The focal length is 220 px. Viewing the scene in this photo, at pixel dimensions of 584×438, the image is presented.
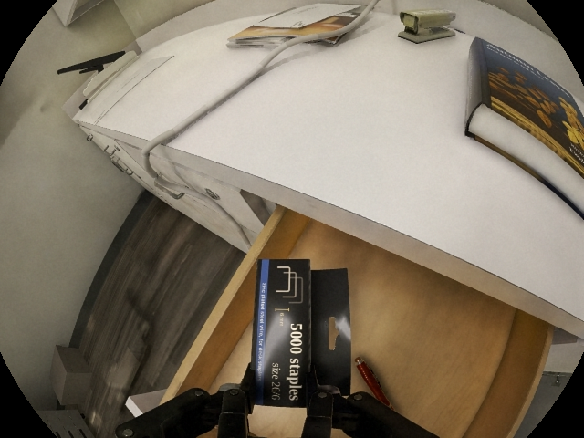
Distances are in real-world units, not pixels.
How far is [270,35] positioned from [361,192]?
32.6 centimetres

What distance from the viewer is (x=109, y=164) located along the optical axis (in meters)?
1.04

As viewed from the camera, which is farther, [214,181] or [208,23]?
[208,23]

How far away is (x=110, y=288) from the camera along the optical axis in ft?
3.86

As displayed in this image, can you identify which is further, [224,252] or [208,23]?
[224,252]

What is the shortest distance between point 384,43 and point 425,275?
1.145ft

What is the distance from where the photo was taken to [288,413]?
20.2cm

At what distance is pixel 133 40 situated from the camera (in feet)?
2.54

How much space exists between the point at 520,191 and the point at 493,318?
0.20 meters

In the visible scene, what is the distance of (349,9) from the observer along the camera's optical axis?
29.6cm

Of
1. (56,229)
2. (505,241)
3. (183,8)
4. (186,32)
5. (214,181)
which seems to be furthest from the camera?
(56,229)

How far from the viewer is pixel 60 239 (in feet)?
2.75

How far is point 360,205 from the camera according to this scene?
0.14 metres

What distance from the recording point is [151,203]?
4.675 ft

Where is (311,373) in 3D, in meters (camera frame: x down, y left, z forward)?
(0.099, -0.013, 0.118)

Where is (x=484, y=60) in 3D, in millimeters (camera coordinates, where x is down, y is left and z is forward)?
(-182, -222, 136)

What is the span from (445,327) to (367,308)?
11.3 cm
